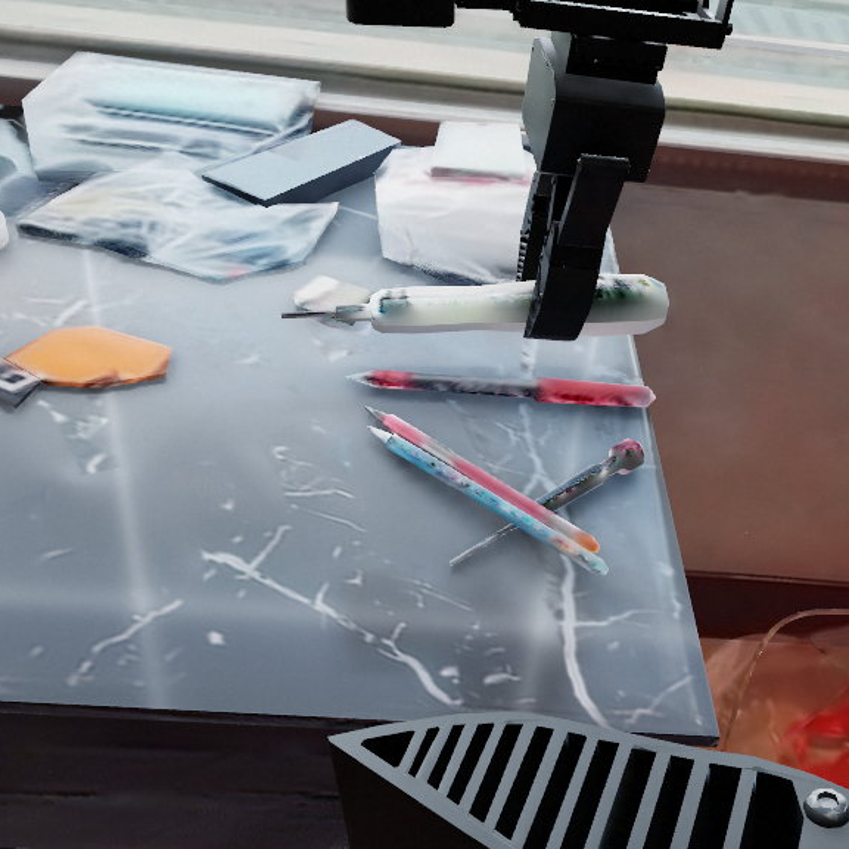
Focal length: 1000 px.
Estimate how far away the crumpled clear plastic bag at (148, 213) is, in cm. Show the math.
True size ≈ 17.0 cm
Edge pixels: (60, 195), (312, 249)
Size in pixels = √((312 - 60)² + (249 - 195)²) = 258 px
Distance from the camera = focal length × true size / size in pixels = 1000 × 17.0 / 258 = 65.9 cm
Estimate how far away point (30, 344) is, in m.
0.54
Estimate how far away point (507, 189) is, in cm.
66.7
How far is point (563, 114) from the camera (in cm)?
45.9
